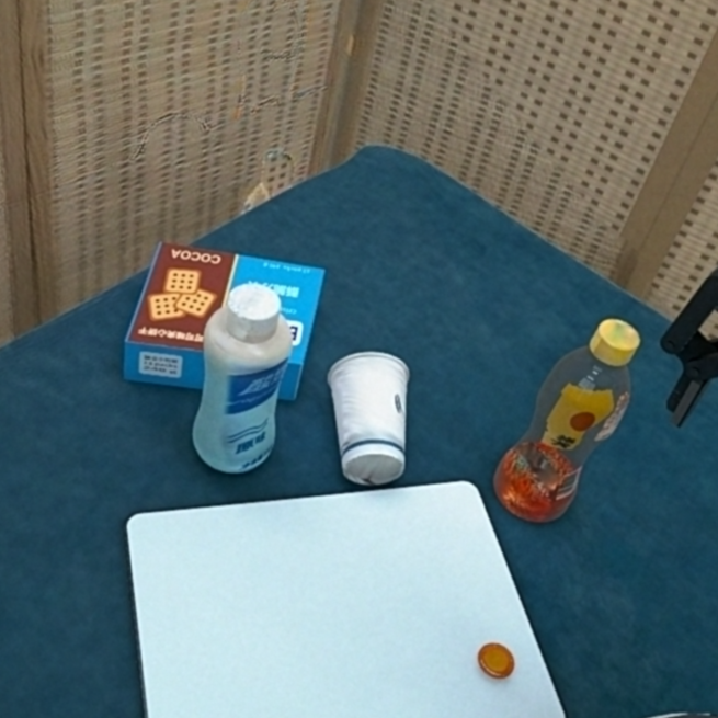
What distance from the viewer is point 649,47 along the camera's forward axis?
123.8 centimetres

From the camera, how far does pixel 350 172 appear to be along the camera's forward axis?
1184 mm

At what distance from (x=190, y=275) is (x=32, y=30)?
0.375 metres

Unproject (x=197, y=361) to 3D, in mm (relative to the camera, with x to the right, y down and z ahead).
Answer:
(-140, 2, 892)

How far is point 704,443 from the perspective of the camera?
38.98 inches

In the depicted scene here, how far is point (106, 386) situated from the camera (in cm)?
90.2

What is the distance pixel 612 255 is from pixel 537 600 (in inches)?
28.10

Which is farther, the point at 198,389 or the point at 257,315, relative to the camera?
the point at 198,389

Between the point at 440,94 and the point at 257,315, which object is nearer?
the point at 257,315

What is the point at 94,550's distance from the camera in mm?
790

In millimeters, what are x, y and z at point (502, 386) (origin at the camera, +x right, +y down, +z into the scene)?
(139, 27, 992)

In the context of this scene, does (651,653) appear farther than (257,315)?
Yes

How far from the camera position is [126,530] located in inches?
31.55

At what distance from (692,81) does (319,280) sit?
57.2 cm

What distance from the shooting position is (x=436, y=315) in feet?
3.427

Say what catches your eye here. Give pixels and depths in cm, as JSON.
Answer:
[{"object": "orange disc", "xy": [491, 664], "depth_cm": 76.9}, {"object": "white paper cup", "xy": [363, 421], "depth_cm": 85.7}, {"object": "clear bottle", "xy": [544, 473], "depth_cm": 84.7}]

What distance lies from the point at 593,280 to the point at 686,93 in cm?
29.4

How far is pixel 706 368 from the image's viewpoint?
0.537 metres
